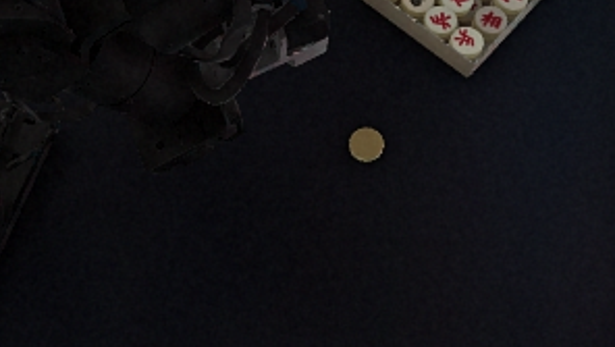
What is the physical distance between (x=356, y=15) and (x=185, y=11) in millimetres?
323

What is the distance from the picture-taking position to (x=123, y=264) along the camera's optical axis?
0.620 m

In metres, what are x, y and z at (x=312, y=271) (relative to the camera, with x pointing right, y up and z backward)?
(0.003, -0.074, -0.631)

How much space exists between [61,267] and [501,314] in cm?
33.2

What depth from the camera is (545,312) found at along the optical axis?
2.082 feet

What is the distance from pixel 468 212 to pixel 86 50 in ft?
1.176

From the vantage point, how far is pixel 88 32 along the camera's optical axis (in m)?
0.397

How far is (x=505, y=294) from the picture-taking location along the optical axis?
637mm

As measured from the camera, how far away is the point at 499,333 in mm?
626

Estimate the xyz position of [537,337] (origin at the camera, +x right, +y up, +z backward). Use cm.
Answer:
(16.6, -12.0, -62.7)

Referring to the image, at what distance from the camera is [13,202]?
1.970ft

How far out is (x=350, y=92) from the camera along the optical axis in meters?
0.687

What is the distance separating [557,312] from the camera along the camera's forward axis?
2.084ft

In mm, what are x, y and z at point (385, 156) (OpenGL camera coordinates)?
(61, 13, -669)

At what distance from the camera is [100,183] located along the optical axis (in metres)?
0.641
